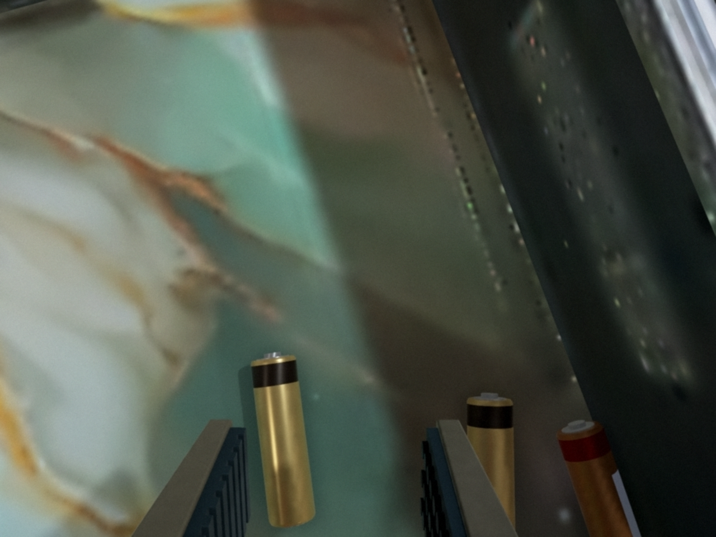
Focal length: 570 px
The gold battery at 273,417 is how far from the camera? The depth of the gold battery at 273,417 is 16.6 cm.
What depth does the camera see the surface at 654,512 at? Along the camera's viewing axis, the surface at 654,512 is 15.8 cm out.
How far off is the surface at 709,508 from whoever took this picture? The surface at 709,508 is at a depth of 12.9 cm.
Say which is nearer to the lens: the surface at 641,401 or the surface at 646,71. When the surface at 641,401 and the surface at 646,71 are compared by distance to the camera, the closer is the surface at 646,71.
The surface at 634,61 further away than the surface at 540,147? nope
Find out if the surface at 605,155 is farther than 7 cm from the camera yep
